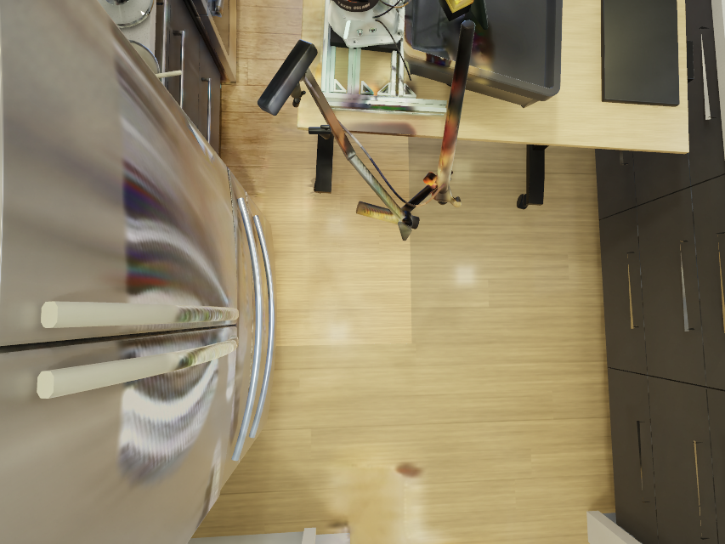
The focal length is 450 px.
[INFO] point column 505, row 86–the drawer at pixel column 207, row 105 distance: 4.0ft
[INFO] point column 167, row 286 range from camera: 2.5ft
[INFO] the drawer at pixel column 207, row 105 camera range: 6.0ft
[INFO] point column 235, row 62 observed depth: 7.2ft
